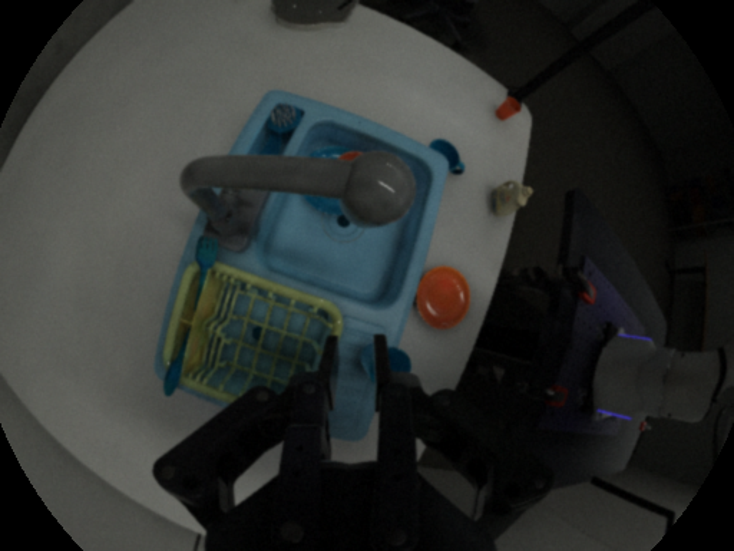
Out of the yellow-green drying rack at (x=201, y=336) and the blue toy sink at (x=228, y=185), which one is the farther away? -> the yellow-green drying rack
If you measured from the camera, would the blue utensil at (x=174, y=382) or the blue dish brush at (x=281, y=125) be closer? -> the blue utensil
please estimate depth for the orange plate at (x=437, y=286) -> 0.424m
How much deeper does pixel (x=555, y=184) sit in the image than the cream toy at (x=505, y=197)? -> 1.013m
